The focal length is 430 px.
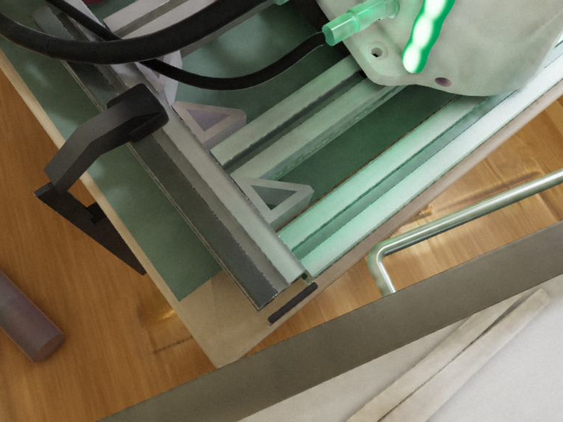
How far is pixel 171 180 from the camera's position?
0.902 feet

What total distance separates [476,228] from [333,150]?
36.57 inches

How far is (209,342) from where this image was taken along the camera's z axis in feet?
0.929

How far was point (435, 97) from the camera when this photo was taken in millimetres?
357

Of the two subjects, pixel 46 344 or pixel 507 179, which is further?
pixel 507 179

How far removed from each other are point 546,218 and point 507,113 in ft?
3.275

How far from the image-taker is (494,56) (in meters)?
0.282

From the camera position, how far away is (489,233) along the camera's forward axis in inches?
44.58

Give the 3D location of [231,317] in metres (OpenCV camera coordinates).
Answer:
(-0.034, 0.073, 0.289)

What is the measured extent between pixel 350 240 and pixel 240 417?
145 mm

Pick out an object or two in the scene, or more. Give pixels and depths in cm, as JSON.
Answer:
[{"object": "chopsticks", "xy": [426, 406], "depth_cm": 31.0}, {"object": "long narrow strip", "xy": [383, 403], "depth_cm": 30.9}]

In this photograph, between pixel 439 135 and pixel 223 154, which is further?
pixel 439 135

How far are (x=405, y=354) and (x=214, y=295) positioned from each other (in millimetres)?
151

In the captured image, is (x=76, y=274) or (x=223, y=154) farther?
(x=76, y=274)

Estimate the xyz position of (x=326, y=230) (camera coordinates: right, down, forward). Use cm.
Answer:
(3.0, 1.3, 29.2)

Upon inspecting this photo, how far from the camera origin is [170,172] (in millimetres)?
276

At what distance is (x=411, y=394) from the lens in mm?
313

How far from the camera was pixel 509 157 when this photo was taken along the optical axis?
121.1 centimetres
